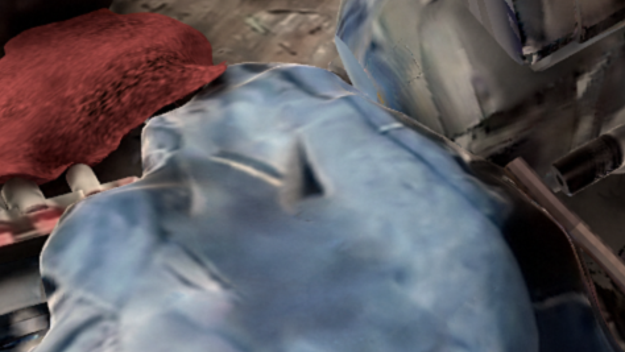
I'm trying to tell which is farther from the camera, the spot at (132, 326) or the red rag at (7, 116).
the red rag at (7, 116)
I'd like the distance from the camera to the spot at (176, 285).
approx. 28.1 centimeters
From the camera, how far is the spot at (512, 12)?
approx. 26.9 centimeters
